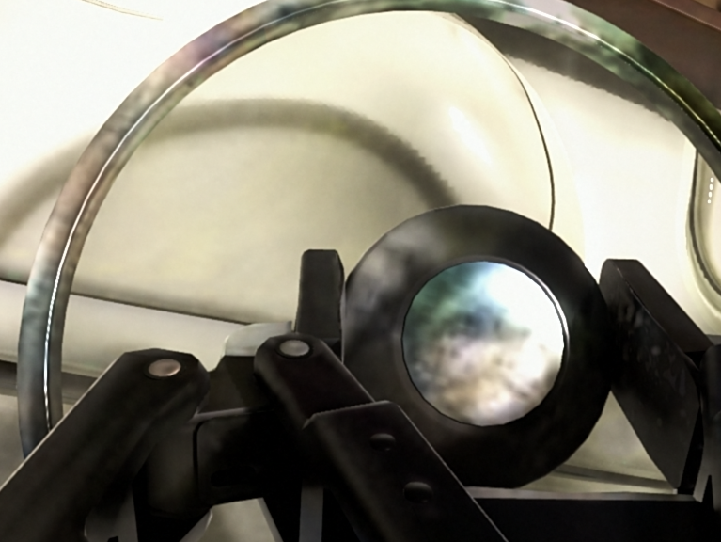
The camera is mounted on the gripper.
Prompt: Can you tell me whether the surface at (293, 473) or the surface at (524, 440) is closer to the camera?
Response: surface at (293, 473)

Prompt: Please verify whether the lens is less than 4 cm from the surface at (41, 533). Answer yes or no.
Response: No.

Prompt: Checking: how far is the surface at (24, 463) from my camera right now? Report lengths in centimetres. Roughly is fine. Just the number.
Response: 10

Prompt: For this image, determine the depth of the surface at (345, 393). Report lengths in centimetres. Roughly is fine. Just the number.
Response: 11

